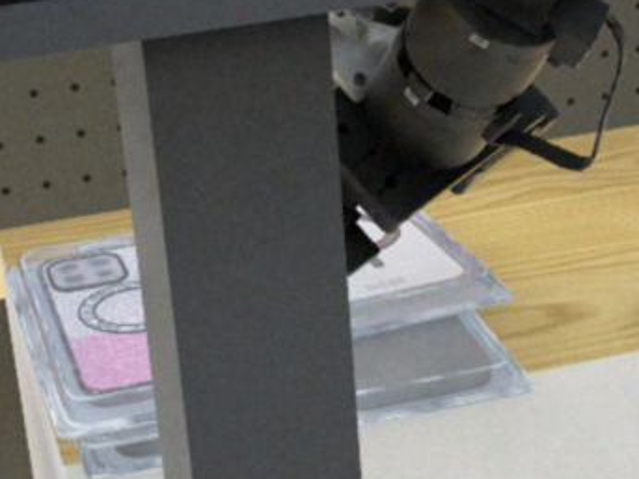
| the pack @ <429, 377> observed depth | 82.3 centimetres. |
| depth of point <494, 390> | 82.8 centimetres. |
| distance the pack @ <429, 377> to point <215, 358> | 32.9 centimetres. |
